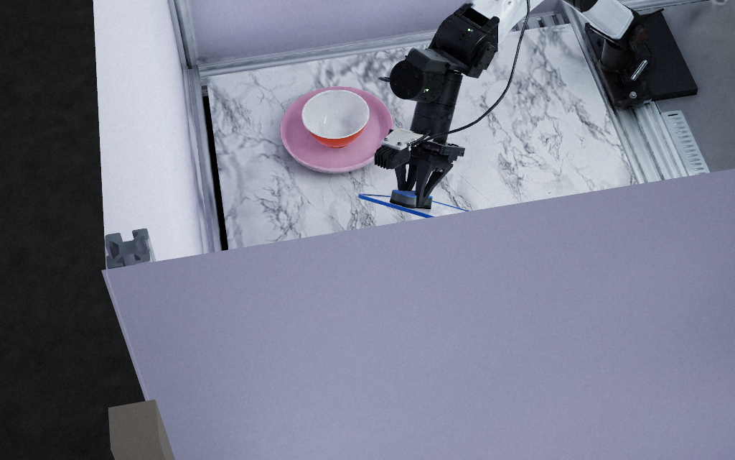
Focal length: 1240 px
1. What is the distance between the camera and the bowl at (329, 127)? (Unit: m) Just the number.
2.19
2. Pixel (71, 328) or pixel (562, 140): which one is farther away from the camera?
pixel (71, 328)
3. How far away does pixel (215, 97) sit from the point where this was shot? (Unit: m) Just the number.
2.27
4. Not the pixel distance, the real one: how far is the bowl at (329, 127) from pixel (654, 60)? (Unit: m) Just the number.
0.61
